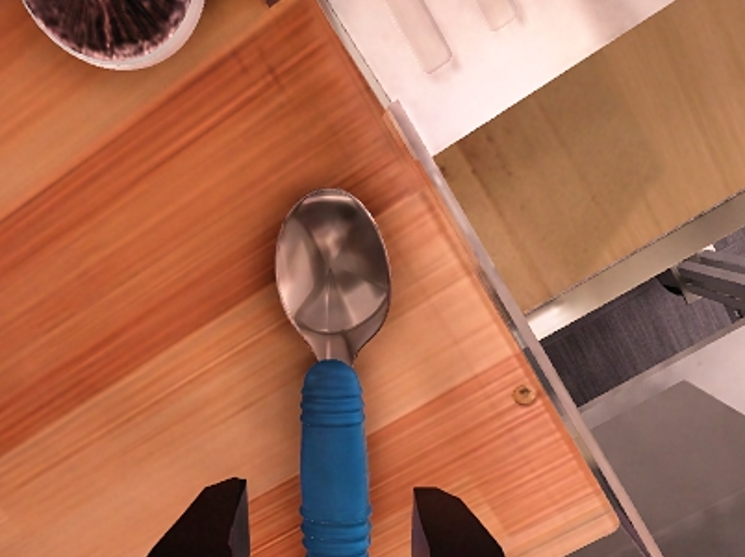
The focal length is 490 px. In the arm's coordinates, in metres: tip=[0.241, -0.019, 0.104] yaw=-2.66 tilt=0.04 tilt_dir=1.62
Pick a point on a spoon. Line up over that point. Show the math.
Spoon: pixel (330, 258)
Spot straight below the gripper: (335, 478)
Gap right in the picture ≈ -0.001 m
Gap up in the picture ≈ 0.068 m
Picture right, in the arm's axes = (cos(yaw), sin(yaw)) = (cos(-2.66), sin(-2.66)) = (-0.886, -0.463)
Picture up, in the arm's axes = (-sin(yaw), cos(yaw)) = (0.463, -0.886)
Move = gap right · picture right + gap up · picture up = -0.001 · (-0.886, -0.463) + 0.068 · (0.463, -0.886) = (0.032, -0.060) m
New position = tip + move = (0.241, -0.019) + (0.032, -0.060) = (0.273, -0.079) m
Length of the move = √(0.032² + (-0.060)²) = 0.068 m
Lined up before moving (within 0.02 m)? 0.068 ≥ 0.02, so no
